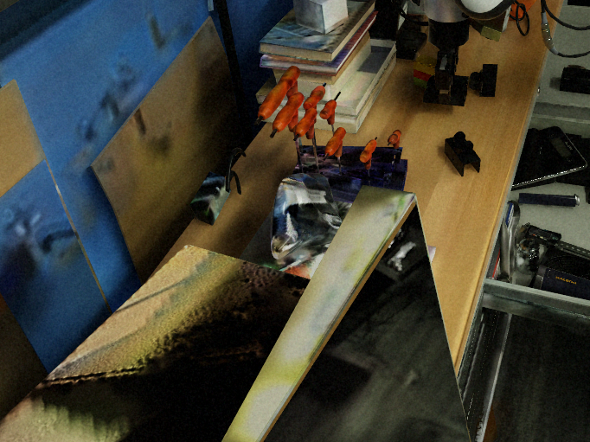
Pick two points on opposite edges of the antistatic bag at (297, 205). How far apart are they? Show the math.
True span ≈ 11.0 cm
Opposite edges: (288, 175), (310, 246)
Span in pixels = √((310 - 288)² + (246 - 175)²) = 74 px
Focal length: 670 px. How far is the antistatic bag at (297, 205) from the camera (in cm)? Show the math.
Depth = focal length · true span / span in pixels = 670 · 11.0 / 74 = 99.6 cm
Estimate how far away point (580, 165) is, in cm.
135.9
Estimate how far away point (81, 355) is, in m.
0.734
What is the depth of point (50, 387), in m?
0.706
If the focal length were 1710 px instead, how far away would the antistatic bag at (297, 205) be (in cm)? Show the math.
Depth = focal length · true span / span in pixels = 1710 · 11.0 / 74 = 254.2 cm
